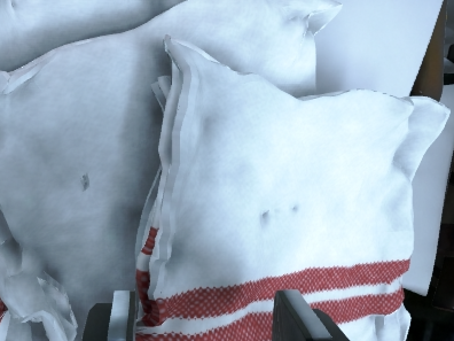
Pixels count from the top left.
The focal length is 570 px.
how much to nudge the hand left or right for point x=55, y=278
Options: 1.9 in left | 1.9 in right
1.9 in left
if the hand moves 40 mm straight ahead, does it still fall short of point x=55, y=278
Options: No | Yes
No
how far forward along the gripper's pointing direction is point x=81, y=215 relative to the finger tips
0.3 in.
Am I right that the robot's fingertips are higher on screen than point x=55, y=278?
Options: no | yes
no
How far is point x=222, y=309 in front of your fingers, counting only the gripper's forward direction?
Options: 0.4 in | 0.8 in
0.4 in
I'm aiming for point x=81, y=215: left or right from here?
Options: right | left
left
